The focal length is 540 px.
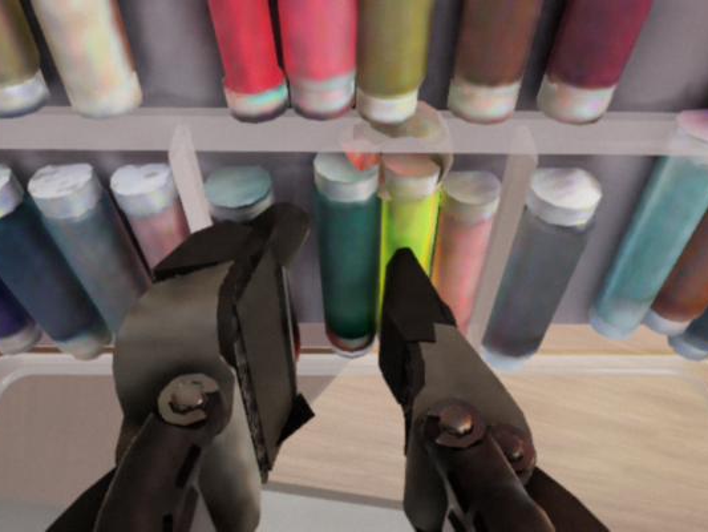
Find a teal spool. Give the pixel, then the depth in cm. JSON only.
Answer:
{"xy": [640, 277], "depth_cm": 13.7}

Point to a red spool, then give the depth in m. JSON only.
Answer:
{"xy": [253, 69], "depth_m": 0.095}

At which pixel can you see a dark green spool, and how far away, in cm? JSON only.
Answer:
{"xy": [344, 185], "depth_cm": 11.0}

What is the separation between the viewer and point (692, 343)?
0.523 feet

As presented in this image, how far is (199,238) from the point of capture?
91 mm

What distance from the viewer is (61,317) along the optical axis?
143mm

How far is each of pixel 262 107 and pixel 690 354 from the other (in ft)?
0.482

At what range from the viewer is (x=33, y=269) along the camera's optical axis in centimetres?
12.9

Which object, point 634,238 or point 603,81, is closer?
point 603,81

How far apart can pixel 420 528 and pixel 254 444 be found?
0.035 m

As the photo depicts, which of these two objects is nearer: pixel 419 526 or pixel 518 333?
pixel 419 526

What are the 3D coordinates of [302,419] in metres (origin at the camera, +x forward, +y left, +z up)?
(0.127, 0.012, -0.036)

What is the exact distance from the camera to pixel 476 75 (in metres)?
0.096

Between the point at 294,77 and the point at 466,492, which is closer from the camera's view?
the point at 466,492

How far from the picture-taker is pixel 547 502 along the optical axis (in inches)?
3.43

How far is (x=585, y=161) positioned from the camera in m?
0.123

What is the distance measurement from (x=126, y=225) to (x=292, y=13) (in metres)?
0.075

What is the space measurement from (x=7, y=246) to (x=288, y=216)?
0.072 m

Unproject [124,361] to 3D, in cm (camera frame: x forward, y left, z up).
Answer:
(8.5, 3.7, -1.5)

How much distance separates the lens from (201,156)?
0.394ft

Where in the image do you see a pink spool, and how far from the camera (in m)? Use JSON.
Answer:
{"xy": [316, 47], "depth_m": 0.090}
